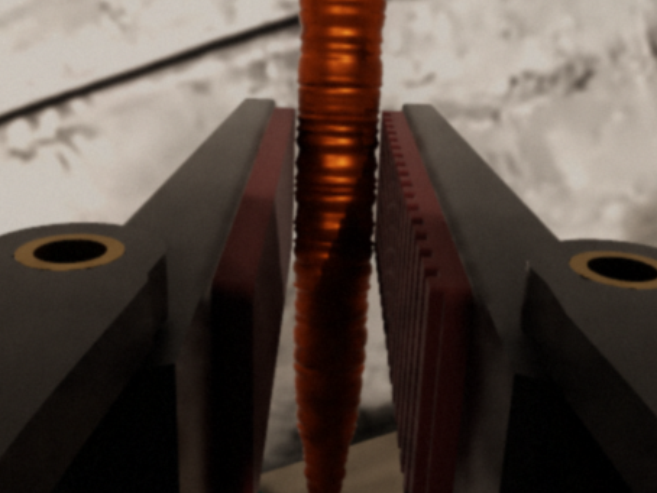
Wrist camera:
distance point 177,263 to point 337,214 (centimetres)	6
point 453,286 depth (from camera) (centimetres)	6
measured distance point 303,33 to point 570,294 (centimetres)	8
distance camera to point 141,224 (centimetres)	7
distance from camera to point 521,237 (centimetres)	7
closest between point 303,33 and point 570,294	point 570,294
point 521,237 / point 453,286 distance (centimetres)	1
